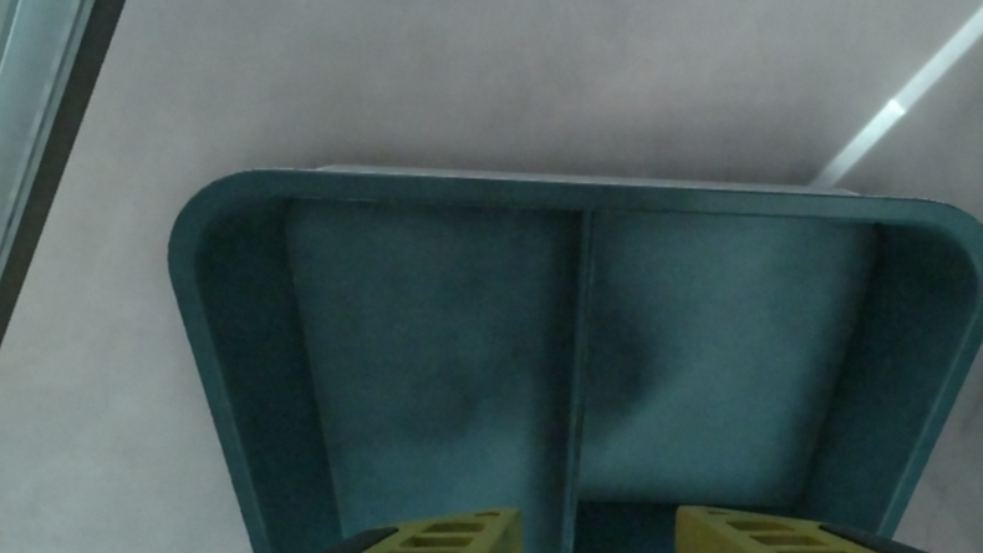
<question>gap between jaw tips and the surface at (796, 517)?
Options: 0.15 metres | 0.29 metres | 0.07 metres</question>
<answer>0.07 metres</answer>
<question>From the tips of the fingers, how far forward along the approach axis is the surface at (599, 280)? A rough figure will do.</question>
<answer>0.01 metres</answer>
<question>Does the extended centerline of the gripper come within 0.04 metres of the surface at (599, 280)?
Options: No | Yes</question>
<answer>No</answer>
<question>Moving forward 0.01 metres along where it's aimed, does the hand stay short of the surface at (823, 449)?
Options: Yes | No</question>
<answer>Yes</answer>
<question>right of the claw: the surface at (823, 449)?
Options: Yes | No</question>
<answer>Yes</answer>
